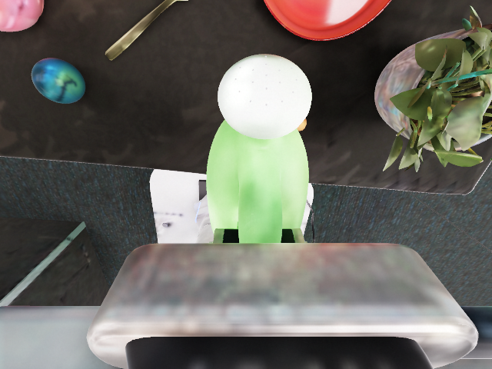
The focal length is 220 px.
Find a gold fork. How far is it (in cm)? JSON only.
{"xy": [125, 42], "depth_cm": 33.6}
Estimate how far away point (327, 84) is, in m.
0.360
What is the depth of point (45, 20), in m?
0.328
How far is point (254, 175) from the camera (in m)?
0.103
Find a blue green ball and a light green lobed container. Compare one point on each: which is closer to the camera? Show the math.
Blue green ball: pixel (52, 86), depth ≈ 31.5 cm
Light green lobed container: pixel (275, 158), depth ≈ 11.3 cm
Comparison: 11.3 < 31.5
Answer: light green lobed container
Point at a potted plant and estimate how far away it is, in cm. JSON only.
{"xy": [440, 88], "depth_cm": 21.1}
